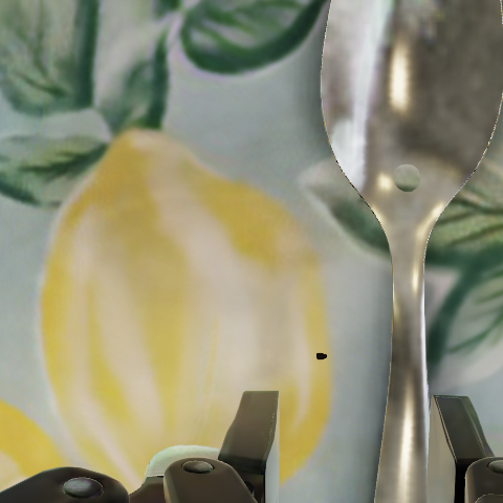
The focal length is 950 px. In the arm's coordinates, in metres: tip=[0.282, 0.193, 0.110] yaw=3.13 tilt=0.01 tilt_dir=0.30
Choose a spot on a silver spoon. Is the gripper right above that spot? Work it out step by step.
Silver spoon: pixel (451, 84)
Where the gripper would land: (351, 398)
Error right in the picture: about 0.019 m
Error up in the picture: about 0.069 m
Picture right, in the arm's axes = (cos(yaw), sin(yaw)) = (cos(3.13), sin(3.13)) = (-1.000, 0.012)
Picture up, in the arm's axes = (-sin(yaw), cos(yaw)) = (-0.012, -1.000)
Move = error right * picture right + error up * picture up = 0.019 * (-1.000, 0.012) + 0.069 * (-0.012, -1.000) = (-0.020, -0.069) m
Goal = tip + move = (0.282, 0.193) + (-0.020, -0.069) = (0.262, 0.124) m
Length of the move = sqrt((-0.020)^2 + (-0.069)^2) = 0.072 m
Lined up (within 0.02 m)? 0.072 >= 0.02, so no
